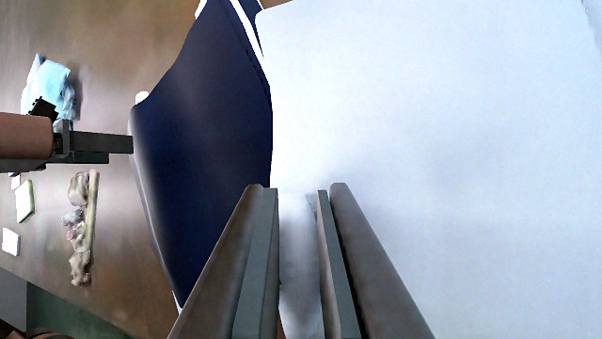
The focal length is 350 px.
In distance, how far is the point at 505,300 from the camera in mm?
107

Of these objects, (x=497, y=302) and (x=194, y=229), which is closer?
(x=497, y=302)

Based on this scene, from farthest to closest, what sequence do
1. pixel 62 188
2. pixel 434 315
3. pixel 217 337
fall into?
pixel 62 188
pixel 434 315
pixel 217 337

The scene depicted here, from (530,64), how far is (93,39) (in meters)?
1.006

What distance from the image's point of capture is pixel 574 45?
118mm

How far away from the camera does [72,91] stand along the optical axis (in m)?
0.909

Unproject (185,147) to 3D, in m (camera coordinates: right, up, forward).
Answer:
(-0.173, 0.033, 0.528)

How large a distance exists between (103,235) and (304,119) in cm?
82.8

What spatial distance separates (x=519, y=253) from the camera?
0.359 ft

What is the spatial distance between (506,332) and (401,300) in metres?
0.090

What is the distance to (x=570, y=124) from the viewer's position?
0.115 meters

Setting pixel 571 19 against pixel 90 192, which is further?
pixel 90 192

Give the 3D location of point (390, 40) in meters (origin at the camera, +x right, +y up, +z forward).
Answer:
(0.028, 0.040, 0.110)

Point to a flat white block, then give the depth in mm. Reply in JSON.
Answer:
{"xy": [12, 247], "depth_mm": 1455}

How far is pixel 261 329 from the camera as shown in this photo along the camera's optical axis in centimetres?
3.8

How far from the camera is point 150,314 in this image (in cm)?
61.7

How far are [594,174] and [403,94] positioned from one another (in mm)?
70

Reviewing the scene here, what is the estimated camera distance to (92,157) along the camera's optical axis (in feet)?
1.575
